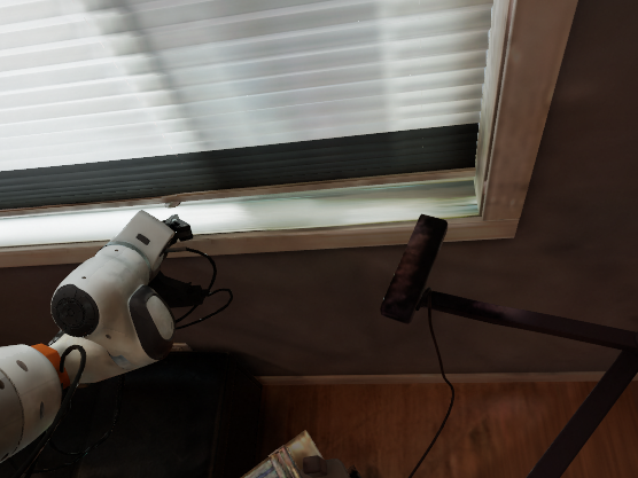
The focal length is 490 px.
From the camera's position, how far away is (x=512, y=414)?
1632 mm

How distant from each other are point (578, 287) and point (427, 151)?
546 millimetres

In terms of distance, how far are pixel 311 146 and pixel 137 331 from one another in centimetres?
39.1

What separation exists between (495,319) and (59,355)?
2.071 ft

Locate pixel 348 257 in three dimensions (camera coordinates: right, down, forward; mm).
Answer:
(61, 38, 1007)

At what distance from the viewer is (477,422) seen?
5.381ft

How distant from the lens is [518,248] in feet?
3.102

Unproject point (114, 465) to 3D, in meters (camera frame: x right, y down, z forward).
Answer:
(-0.569, 0.631, 1.377)

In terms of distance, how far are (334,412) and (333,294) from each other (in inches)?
30.08

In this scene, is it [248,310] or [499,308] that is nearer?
[499,308]

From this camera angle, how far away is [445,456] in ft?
5.269

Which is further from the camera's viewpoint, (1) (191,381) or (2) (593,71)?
(1) (191,381)

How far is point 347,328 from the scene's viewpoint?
1.348 meters

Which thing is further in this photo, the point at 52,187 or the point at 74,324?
the point at 52,187

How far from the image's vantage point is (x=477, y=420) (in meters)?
1.644

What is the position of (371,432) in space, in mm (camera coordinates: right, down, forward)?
(181, 669, 1690)

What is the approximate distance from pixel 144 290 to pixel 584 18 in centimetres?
65.7

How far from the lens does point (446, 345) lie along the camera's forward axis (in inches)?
56.34

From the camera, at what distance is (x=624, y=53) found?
0.562m

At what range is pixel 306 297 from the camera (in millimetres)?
1186

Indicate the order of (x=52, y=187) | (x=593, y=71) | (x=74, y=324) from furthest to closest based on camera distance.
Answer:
(x=52, y=187), (x=74, y=324), (x=593, y=71)

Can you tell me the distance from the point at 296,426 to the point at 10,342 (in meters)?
0.979

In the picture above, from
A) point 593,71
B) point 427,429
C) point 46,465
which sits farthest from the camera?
point 427,429
